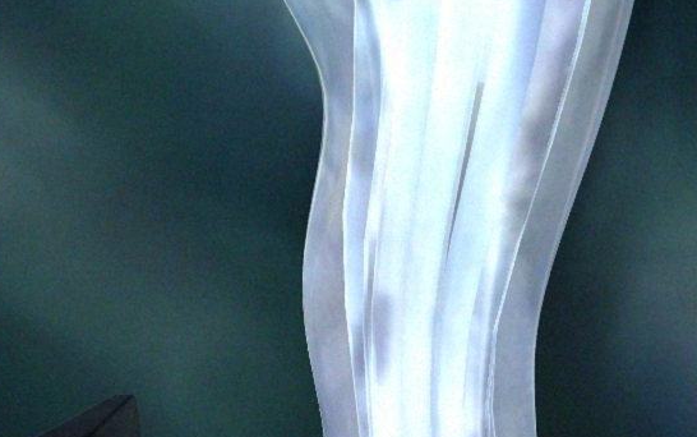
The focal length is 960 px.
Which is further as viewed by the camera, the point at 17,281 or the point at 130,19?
the point at 17,281

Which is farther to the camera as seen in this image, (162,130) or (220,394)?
(220,394)

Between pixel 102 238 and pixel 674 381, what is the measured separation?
12.3 centimetres

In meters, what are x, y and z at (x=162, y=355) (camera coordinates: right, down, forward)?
(-0.039, 0.029, 0.202)

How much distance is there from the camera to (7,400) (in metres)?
0.21

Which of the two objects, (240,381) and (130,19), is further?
(240,381)

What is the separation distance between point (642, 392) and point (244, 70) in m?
0.11

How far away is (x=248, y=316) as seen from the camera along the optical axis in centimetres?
19.8

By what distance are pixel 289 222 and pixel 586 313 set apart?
0.06 metres

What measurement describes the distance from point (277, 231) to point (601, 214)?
64 millimetres

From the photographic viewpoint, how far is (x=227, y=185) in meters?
0.19

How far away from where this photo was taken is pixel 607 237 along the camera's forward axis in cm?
18.9

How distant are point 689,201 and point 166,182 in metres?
0.10

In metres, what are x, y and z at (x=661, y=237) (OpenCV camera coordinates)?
(0.062, 0.004, 0.189)

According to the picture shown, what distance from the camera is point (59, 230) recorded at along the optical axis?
191mm

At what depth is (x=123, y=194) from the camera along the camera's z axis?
187mm

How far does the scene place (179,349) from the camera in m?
0.20

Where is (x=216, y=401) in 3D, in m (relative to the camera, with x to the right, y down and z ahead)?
(-0.028, 0.039, 0.207)

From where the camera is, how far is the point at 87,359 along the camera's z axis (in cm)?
20.3

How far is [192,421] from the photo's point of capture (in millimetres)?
209

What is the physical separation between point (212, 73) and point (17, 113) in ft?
0.12
